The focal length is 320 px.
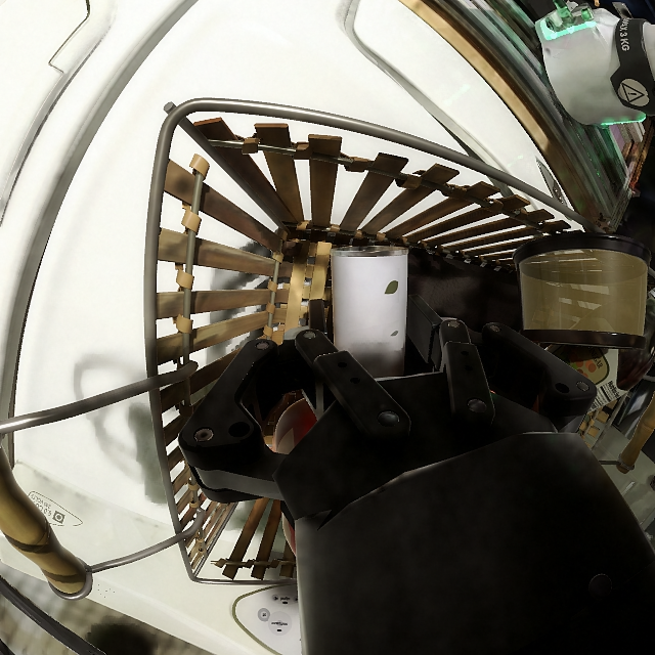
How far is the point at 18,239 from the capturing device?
13.1 centimetres

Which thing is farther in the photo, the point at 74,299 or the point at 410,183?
the point at 74,299

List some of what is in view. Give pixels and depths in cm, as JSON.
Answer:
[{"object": "translucent cylinder", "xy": [571, 293], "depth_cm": 11.4}, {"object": "slatted basket", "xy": [237, 165], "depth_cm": 9.9}]

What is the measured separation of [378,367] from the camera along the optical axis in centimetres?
16.4

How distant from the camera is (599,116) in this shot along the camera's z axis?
23.4 centimetres

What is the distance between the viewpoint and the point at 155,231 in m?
0.072

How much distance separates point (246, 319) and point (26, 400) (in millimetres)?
217

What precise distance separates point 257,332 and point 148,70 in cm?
17.8

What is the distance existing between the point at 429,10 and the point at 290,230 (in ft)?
1.140

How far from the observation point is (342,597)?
35 millimetres

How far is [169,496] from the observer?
11.2cm

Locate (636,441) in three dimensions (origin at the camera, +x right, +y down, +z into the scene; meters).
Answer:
(0.297, 0.110, 0.191)

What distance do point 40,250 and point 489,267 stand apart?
0.325 metres

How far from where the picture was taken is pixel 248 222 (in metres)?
0.122

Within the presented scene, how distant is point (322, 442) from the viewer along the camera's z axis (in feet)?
0.259

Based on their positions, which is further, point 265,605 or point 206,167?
point 265,605

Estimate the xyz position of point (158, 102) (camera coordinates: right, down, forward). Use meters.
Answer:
(-0.094, -0.125, 0.129)

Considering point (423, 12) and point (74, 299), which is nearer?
point (74, 299)
